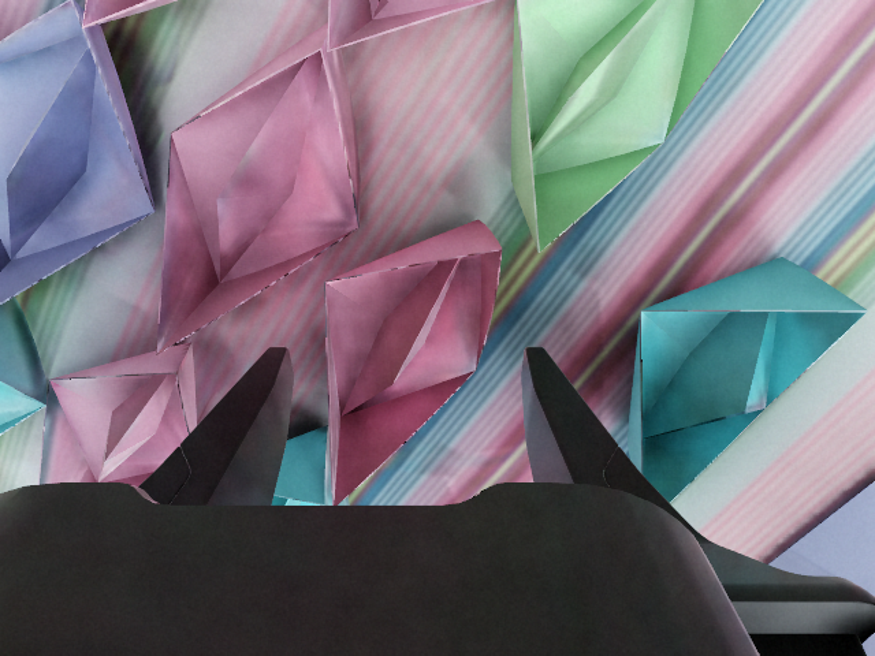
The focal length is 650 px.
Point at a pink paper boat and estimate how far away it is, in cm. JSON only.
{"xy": [398, 343], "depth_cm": 14.8}
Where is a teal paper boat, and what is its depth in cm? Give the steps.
Position in the image: (689, 375)
Opposite edges: (627, 433), (800, 266)
Size in pixels = sqrt((800 - 627)^2 + (433 - 266)^2) = 240 px
True size ≈ 5.8 cm
Depth = focal length * true size / size in pixels = 650 * 5.8 / 240 = 15.7 cm
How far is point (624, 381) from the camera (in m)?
0.17
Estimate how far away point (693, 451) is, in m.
0.17
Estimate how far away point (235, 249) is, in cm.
14.6
